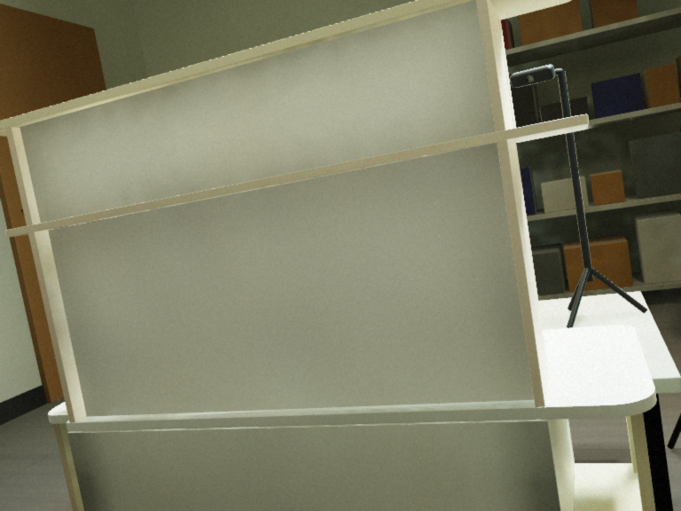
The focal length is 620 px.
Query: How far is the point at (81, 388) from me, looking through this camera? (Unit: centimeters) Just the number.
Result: 82.8
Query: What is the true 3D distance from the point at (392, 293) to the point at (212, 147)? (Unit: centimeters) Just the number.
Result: 26.0
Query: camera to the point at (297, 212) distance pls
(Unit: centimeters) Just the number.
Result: 67.5
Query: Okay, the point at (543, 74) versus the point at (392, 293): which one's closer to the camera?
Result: point at (392, 293)
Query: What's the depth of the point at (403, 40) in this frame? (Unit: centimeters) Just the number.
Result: 60.3
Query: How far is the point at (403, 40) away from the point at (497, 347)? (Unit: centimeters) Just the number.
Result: 31.7
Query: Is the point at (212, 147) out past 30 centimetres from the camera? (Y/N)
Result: Y
